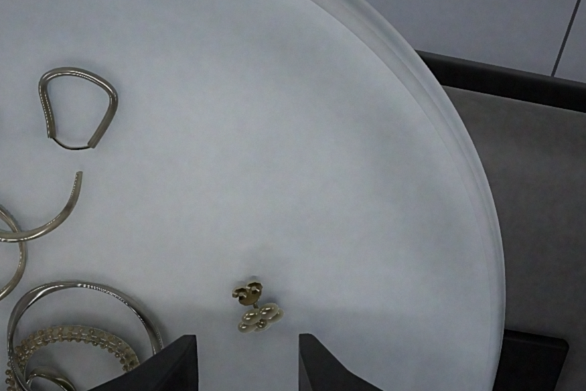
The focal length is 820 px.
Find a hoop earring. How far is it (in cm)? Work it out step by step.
Pixel: (48, 120)
Edges: (78, 67), (78, 150)
Apparent size = 150 - 67 = 83 px
Physical size ~ 1.9 cm
Depth = focal length * physical size / apparent size = 820 * 1.9 / 83 = 18.8 cm
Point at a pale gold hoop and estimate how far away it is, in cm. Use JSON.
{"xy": [26, 236], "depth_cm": 19.5}
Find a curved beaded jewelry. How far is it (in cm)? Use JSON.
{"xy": [108, 342], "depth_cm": 20.5}
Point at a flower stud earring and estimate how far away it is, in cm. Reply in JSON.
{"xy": [245, 293], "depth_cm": 19.7}
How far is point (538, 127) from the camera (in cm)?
49.9
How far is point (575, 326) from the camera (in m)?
0.527
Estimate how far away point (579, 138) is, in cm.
50.0
